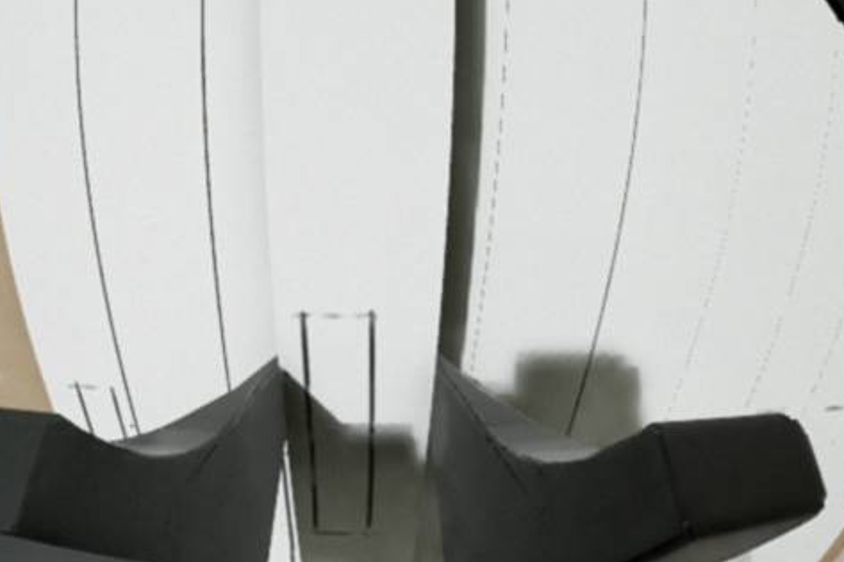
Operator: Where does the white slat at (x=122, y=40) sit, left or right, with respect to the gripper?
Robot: left
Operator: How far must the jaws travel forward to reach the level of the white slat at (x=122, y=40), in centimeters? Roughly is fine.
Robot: 6 centimetres
